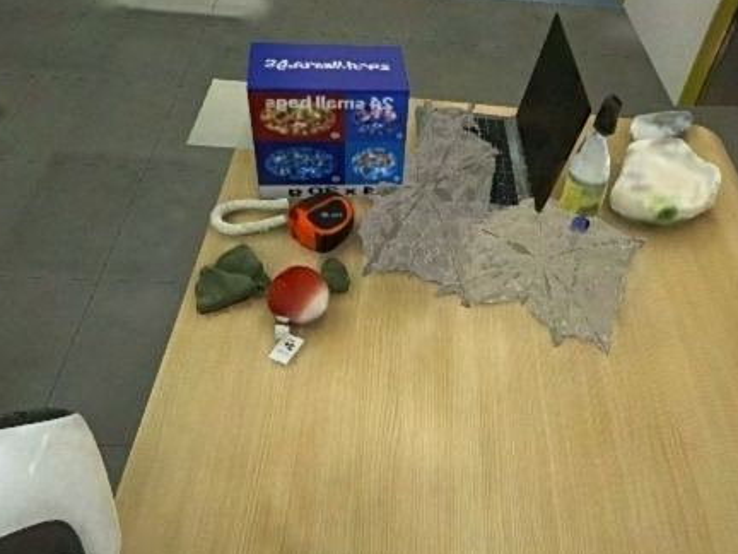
Q1. Which object lies further away from the lens, the plush radish at [299, 294] or the spray bottle at [590, 194]?
A1. the spray bottle

Q2. Is the tape measure at [313, 218] out past 50cm from the camera?
A2. yes

Q3. Calculate the distance from the surface at [344, 154] to the surface at [728, 385].
A3. about 64.2cm

Q4. How much distance separates the camera from the white bag at [661, 170]?
A4. about 107.7cm

Q5. Along the viewing direction, how far away is the white rope at [257, 206]?
A5. about 105.2cm

Q6. If you stretched a string from the tape measure at [313, 218] straight to the white rope at [257, 206], how long would it be?
A6. about 10.7cm

